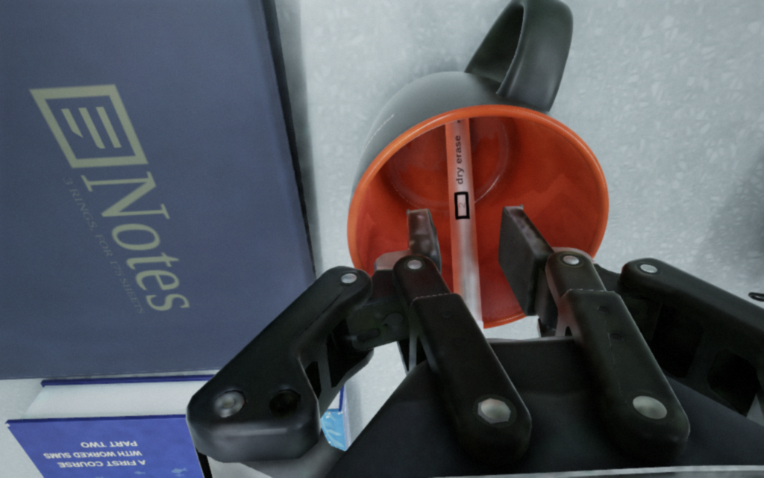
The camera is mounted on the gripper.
> Tell me how far the end effector's fingertips are from point column 4, row 202. (Unit: centimetres) Reply in plain English.
Straight-line range from the fingertips to point column 4, row 202: 21.4 cm.
> Still short of point column 299, row 111 after the jaws advance 5 cm straight ahead?
Yes
> How far are the pincers' tips from point column 30, row 291 in centimetres? Use a full sentence.
The distance from the fingertips to point column 30, row 291 is 24.2 cm.
> Horizontal and vertical move so the jaws point at point column 299, row 111 in centimetres? Use a full sentence.
Aligning the claw with point column 299, row 111 in the gripper frame takes 6.9 cm to the left and 3.2 cm up.
